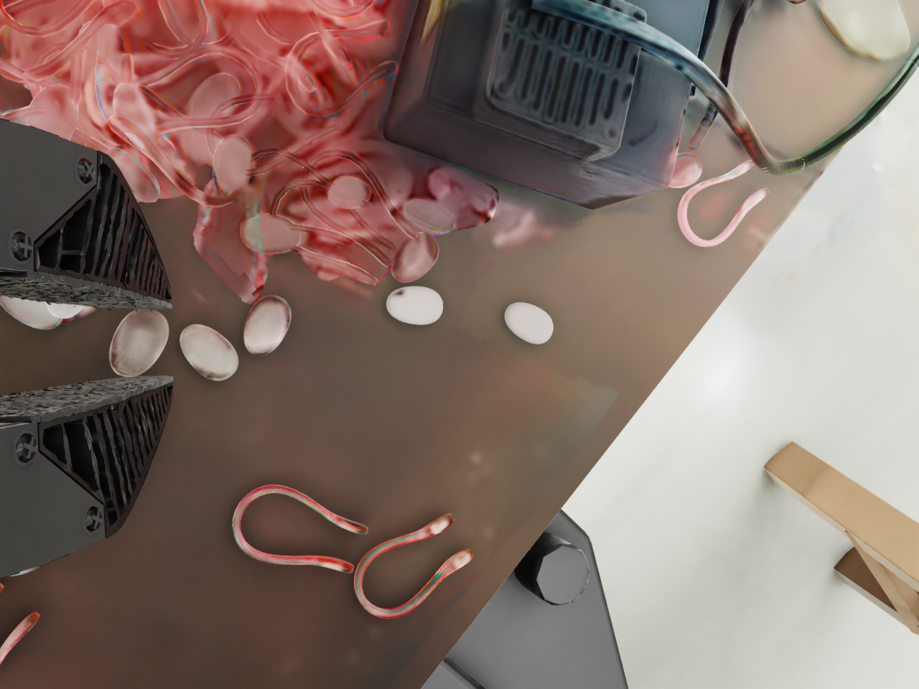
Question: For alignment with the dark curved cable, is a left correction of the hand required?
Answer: no

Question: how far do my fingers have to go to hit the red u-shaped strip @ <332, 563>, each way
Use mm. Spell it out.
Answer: right by thirty-eight millimetres, then down by sixty-five millimetres, then forward by thirty-three millimetres

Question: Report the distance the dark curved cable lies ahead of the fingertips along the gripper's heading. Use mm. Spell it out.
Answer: fifty-two millimetres

